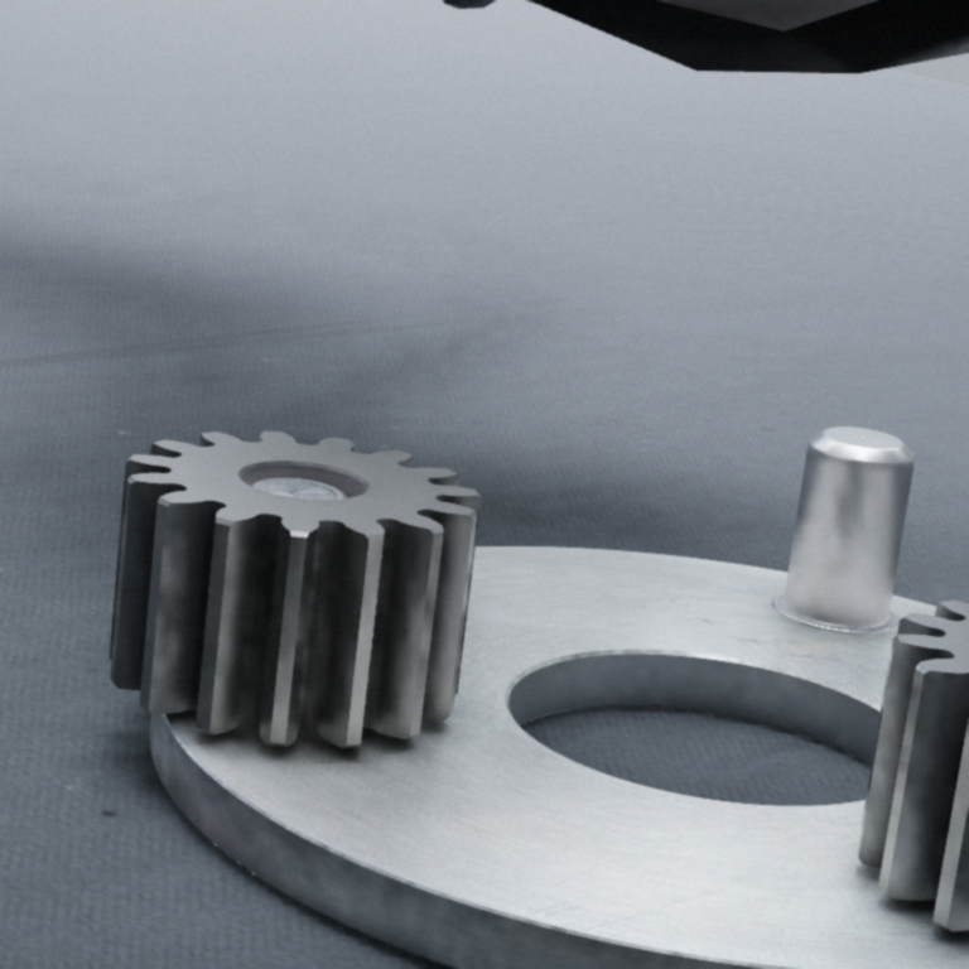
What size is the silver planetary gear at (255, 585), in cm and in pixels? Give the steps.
Real size ≈ 4.1 cm
Edges: (116, 571), (467, 608)
Apparent size = √((467 - 116)² + (608 - 571)²) = 353 px
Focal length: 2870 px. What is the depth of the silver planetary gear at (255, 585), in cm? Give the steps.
Depth = focal length · real size / apparent size = 2870 · 4.1 / 353 = 33.3 cm
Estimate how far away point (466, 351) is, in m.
0.564
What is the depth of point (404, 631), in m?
0.330
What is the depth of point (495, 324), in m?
0.589
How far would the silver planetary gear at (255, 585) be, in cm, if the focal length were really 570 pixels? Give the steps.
Depth = focal length · real size / apparent size = 570 · 4.1 / 353 = 6.6 cm
